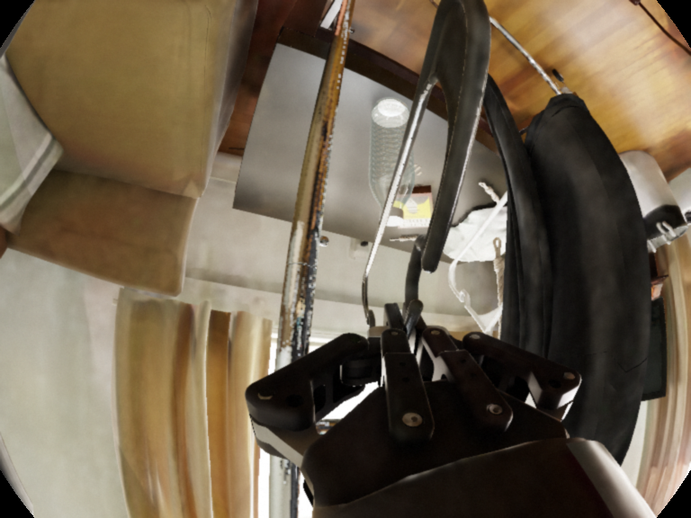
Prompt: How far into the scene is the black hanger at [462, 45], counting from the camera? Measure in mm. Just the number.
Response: 60

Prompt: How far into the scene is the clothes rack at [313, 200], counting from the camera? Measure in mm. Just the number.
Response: 210

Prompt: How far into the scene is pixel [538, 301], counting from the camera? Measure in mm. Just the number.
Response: 160

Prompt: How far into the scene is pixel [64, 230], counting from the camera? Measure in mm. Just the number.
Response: 509

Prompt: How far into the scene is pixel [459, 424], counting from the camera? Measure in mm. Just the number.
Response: 67

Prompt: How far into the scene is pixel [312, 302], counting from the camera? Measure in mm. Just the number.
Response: 195

